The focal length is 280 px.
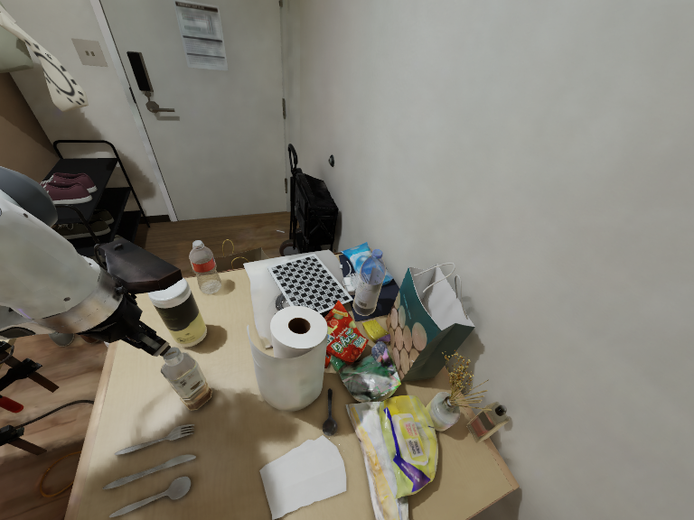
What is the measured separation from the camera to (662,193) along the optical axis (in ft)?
1.15

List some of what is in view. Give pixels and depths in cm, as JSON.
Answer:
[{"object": "white paper towel roll", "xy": [304, 329], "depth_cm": 61.6}, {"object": "white napkin", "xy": [312, 478], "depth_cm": 61.6}, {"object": "paper shopping bag", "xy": [416, 347], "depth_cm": 71.0}]

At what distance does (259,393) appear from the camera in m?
0.74

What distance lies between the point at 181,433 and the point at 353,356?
0.44m

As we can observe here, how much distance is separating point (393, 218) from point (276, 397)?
0.71m

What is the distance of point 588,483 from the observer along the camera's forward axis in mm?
500

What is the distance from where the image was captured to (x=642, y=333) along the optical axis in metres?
0.39

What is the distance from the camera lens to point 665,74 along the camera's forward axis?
1.093 feet

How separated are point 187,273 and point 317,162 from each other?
120.6cm

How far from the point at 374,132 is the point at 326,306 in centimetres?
70.0

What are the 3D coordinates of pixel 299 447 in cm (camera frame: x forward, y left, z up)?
(65.6, 10.6, -44.1)

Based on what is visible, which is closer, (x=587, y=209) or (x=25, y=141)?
(x=587, y=209)

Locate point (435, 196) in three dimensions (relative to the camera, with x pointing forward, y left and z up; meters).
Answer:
(0.795, -0.264, 0.187)

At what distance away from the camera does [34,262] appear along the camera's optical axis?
293 mm

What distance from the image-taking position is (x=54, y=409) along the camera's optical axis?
132.8cm

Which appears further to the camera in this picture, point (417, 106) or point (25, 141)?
point (25, 141)

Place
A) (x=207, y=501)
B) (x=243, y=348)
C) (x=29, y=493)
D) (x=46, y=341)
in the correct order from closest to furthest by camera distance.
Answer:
1. (x=207, y=501)
2. (x=243, y=348)
3. (x=29, y=493)
4. (x=46, y=341)

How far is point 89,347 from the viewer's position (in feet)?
5.12
